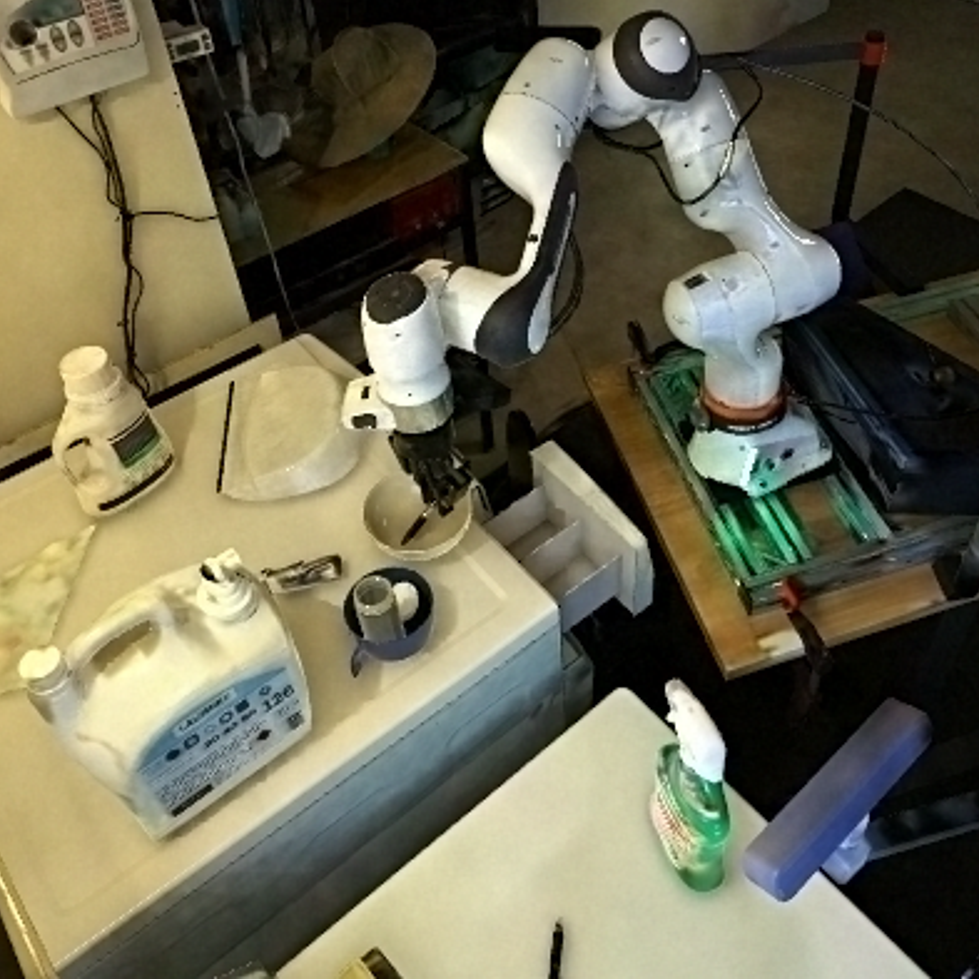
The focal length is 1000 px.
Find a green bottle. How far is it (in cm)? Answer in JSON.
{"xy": [703, 823], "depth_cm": 97.5}
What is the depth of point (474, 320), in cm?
111.5
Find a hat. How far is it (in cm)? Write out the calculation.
Location: (349, 108)
Edges: (296, 161), (416, 27)
Size in the image = sqrt((416 - 296)^2 + (161 - 27)^2) = 180 px
Real size ≈ 37.6 cm
Depth = focal length * real size / size in the image = 1000 * 37.6 / 180 = 208.9 cm
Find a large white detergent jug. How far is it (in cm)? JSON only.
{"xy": [158, 671], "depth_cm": 95.2}
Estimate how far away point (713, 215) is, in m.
1.30
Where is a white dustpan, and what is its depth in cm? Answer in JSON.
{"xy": [280, 452], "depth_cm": 139.3}
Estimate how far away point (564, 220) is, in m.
1.16
